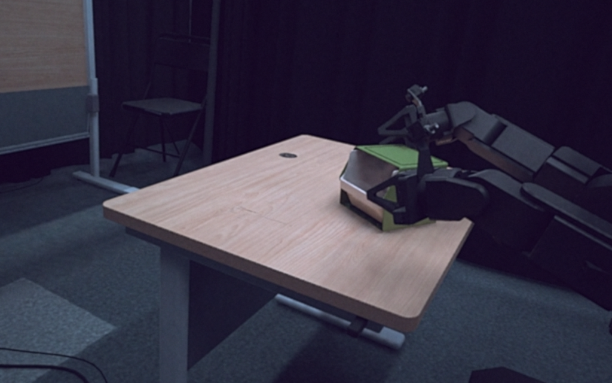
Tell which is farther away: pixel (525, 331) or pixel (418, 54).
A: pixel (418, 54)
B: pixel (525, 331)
A: pixel (418, 54)
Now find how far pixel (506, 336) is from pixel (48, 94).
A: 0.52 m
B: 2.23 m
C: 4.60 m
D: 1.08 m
B: 2.23 m
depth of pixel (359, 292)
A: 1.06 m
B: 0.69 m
B: 0.69 m
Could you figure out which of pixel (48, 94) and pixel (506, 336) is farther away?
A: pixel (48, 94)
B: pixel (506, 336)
A: pixel (48, 94)
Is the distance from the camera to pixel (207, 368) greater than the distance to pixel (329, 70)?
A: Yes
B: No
B: No
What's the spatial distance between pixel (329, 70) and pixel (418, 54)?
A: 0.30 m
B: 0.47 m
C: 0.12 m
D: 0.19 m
B: 0.47 m
